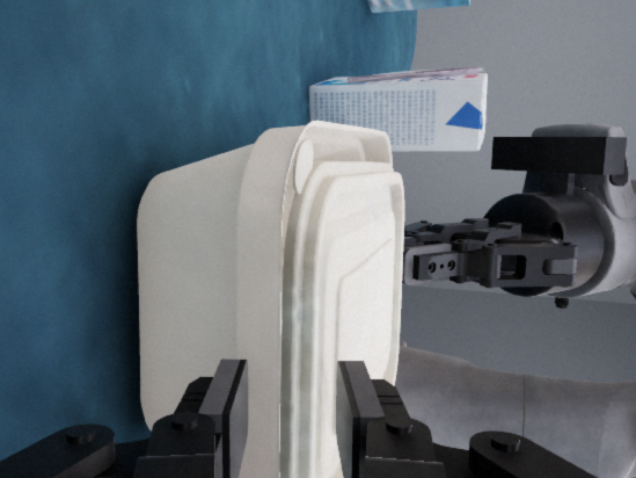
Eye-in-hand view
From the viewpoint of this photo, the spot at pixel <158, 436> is 11 centimeters away.
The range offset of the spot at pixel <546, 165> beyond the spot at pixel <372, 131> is 18 centimeters.
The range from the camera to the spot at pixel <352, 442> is 13 centimeters.
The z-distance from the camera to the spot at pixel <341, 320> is 21 centimeters.
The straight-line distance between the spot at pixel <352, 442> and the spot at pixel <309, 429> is 6 centimeters.
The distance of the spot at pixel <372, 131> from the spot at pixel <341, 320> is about 10 centimeters.
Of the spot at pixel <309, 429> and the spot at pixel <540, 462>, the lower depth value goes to the spot at pixel <540, 462>.
